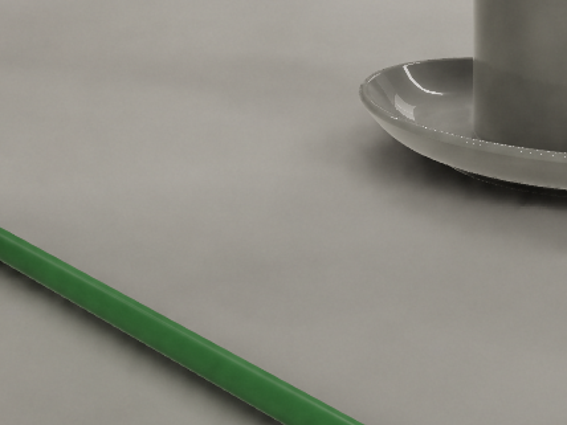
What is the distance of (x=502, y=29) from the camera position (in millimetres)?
408

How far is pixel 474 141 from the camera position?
386mm

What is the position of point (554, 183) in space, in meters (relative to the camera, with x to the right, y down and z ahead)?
(0.085, -0.009, 0.389)

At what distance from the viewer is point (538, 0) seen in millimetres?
395

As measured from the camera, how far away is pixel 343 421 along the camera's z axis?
9.47 inches

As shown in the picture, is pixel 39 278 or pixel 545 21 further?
pixel 545 21

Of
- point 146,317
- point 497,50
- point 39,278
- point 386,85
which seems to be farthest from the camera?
point 386,85

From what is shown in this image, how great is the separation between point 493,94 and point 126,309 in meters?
0.183

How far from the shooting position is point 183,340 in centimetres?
27.2

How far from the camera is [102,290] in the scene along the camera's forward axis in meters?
0.294

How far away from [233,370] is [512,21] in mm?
193

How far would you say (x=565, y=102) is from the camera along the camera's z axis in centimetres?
40.4

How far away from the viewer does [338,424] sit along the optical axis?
240 millimetres

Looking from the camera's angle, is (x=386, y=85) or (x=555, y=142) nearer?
(x=555, y=142)

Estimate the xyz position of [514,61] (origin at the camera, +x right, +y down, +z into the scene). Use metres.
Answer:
(0.076, -0.050, 0.408)

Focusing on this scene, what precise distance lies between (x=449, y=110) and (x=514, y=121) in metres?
0.062

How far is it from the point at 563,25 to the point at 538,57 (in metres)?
0.014
